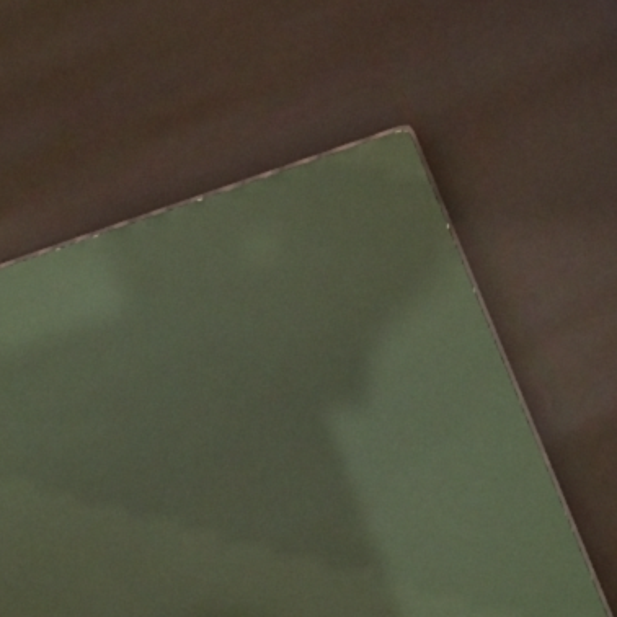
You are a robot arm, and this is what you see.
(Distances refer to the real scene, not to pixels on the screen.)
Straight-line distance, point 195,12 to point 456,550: 10.8 centimetres.
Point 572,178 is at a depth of 17.8 centimetres.
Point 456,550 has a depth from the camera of 15.6 centimetres.
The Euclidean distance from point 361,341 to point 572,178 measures 5.0 centimetres.
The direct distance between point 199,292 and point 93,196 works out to 2.7 centimetres.
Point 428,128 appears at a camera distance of 17.7 centimetres.
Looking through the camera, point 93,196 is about 16.9 centimetres away.
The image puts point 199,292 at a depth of 16.2 centimetres.
